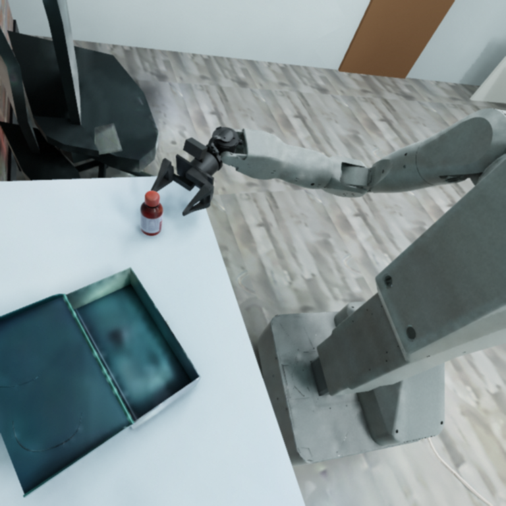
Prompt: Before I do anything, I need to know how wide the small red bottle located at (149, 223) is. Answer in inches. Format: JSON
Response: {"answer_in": 1.8}

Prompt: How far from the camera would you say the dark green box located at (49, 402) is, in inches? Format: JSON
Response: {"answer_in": 18.5}

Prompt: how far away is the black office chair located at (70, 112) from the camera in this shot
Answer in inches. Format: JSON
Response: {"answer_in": 44.4}

